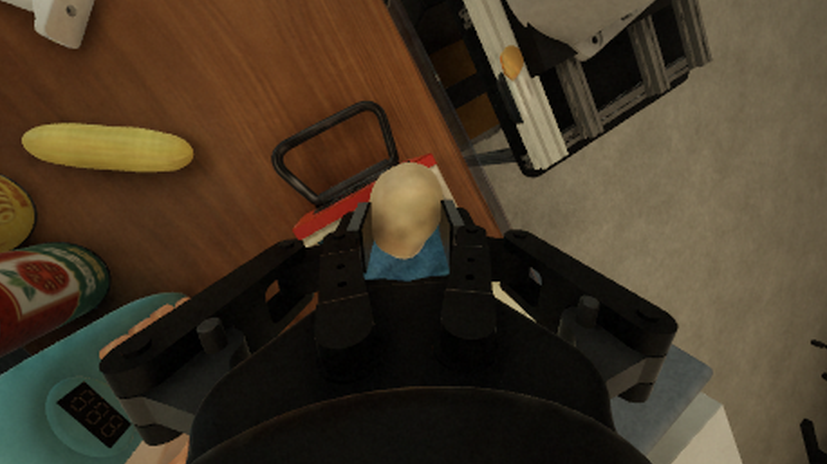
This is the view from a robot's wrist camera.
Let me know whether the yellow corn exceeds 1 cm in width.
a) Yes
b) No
a
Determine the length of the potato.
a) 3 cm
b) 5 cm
b
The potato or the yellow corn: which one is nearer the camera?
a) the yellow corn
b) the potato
b
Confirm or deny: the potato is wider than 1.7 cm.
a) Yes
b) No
a
